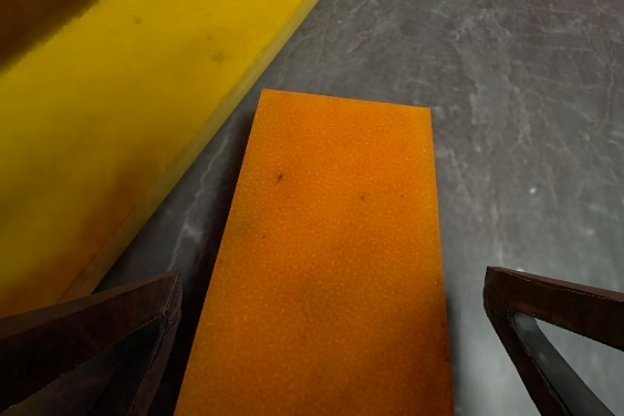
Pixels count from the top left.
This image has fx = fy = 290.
Q: State the up/down offset of the surface at (0, 251) from the gripper's pointing line in the gripper frame. Answer in a sentence.
A: In the gripper frame, the vertical correction needed to align with the surface at (0, 251) is 0.3 inches up.
Q: How far laterally do the gripper fingers have to travel to be aligned with the surface at (0, 251)? Answer in a sentence.
A: The horizontal offset in the image from the tool tip to the surface at (0, 251) is 4.4 inches left.
Q: Tell me the distance from the camera to the surface at (0, 251). Answer in a sentence.
A: The camera sees the surface at (0, 251) at a depth of 3.9 inches.
